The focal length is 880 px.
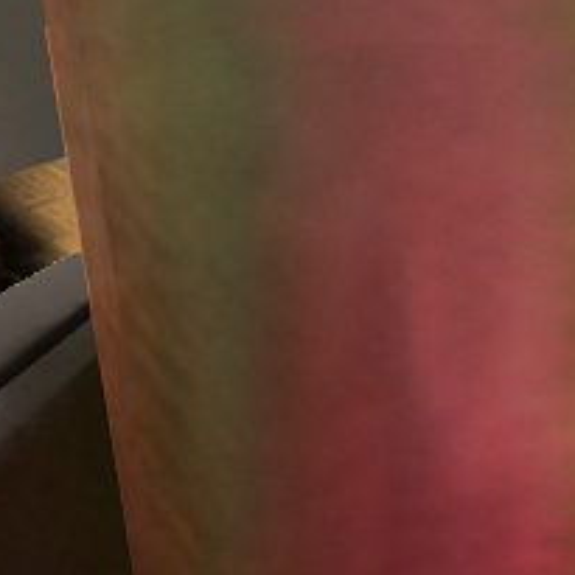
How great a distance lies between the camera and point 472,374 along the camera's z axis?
0.026 m

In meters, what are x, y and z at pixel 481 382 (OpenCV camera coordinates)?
(0.006, 0.003, 0.026)

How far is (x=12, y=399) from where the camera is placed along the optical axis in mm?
46

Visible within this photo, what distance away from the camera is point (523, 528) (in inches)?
1.09

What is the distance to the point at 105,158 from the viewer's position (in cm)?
3.3

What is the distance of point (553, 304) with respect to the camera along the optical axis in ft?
0.082

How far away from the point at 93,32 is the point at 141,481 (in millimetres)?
18

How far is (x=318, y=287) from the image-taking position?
2.7 cm

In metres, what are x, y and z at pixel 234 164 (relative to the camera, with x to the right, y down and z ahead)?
(-0.002, -0.004, 0.028)

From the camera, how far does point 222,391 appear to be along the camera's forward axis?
31 millimetres

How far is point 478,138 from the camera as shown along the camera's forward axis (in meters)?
0.024

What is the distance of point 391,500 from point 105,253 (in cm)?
1.4

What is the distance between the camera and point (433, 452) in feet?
0.091

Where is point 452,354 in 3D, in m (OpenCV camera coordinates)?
(0.005, 0.002, 0.026)
